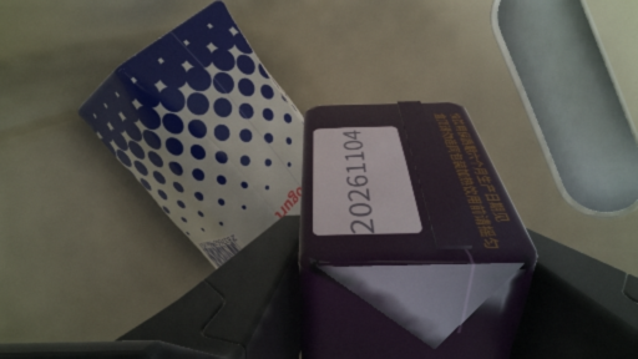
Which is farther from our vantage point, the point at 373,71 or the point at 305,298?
the point at 373,71

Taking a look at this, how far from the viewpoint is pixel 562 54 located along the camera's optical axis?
0.592ft

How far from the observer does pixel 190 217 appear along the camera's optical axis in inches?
6.59

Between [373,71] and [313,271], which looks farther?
[373,71]

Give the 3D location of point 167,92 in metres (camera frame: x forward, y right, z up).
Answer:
(0.147, -0.041, 0.024)

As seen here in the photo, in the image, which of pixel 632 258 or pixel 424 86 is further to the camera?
pixel 424 86

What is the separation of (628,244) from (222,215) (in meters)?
0.125

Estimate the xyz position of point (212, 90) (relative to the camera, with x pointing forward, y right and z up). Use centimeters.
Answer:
(15.5, -3.0, 2.5)

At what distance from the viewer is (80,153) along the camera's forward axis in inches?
6.84

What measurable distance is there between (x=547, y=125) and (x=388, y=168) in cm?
12.4

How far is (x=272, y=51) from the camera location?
22.6 centimetres

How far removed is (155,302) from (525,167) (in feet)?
0.430

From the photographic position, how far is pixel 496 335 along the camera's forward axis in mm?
80

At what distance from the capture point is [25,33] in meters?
0.149

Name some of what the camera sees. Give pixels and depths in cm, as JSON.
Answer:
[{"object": "purple drink carton", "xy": [384, 289], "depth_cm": 7.4}]

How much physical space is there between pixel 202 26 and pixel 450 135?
3.65 inches

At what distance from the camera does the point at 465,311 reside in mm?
76

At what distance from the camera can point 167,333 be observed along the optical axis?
0.060m
